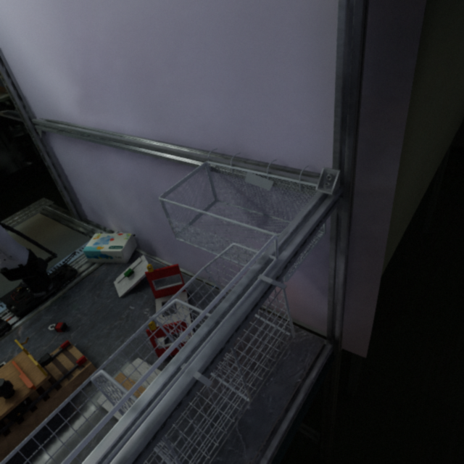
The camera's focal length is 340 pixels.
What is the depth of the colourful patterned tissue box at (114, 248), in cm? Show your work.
Real span ≈ 15.6 cm
Opposite edges: (84, 248), (135, 248)
Span in the image = 135 − 84 = 51 px
Distance = focal length × real span / span in the image = 340 × 15.6 / 51 = 104.0 cm
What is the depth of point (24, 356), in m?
0.745
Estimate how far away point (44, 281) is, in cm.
98.8
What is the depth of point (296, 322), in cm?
88.2
